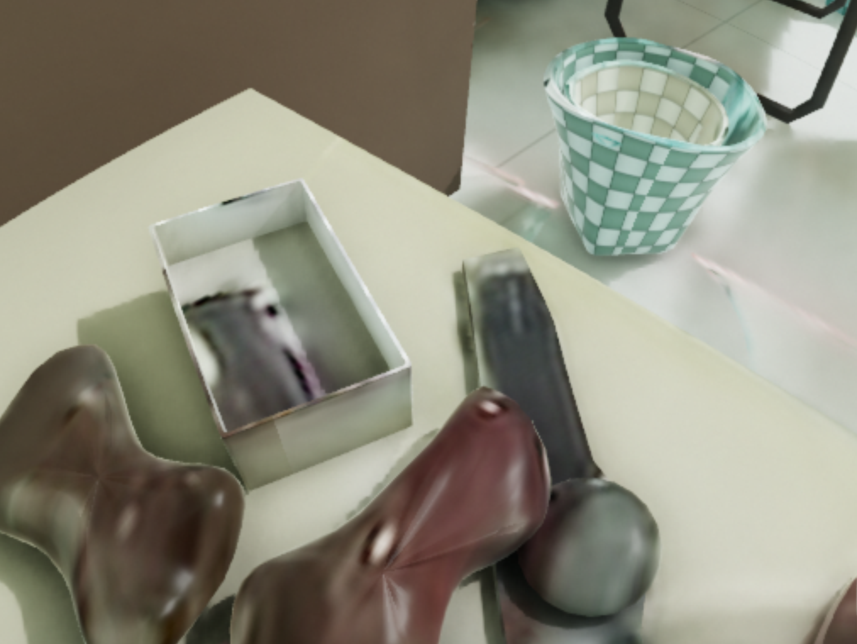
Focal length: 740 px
> How wide does the hand have to open to take the white box at (280, 290)? Answer in millimetres. Answer in a sentence.
The true width of the white box at (280, 290) is 53 millimetres.
